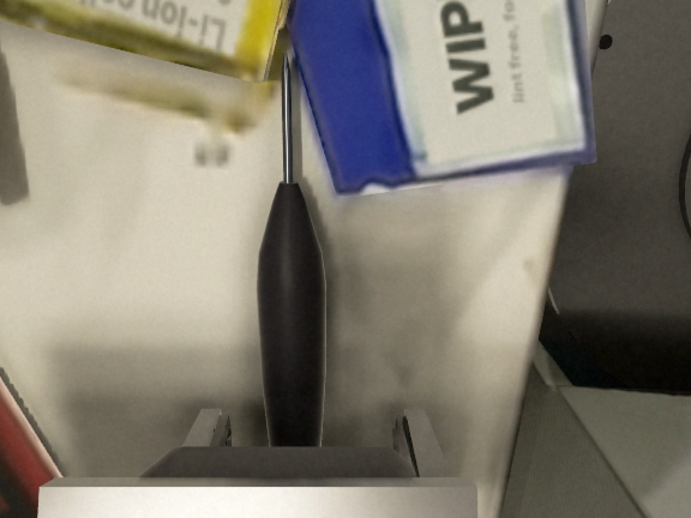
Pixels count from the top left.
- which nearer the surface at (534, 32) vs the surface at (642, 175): The surface at (534, 32).
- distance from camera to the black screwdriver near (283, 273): 10.6 centimeters.
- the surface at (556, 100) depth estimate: 10.6 centimeters.
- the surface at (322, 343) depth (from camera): 11.5 centimeters.
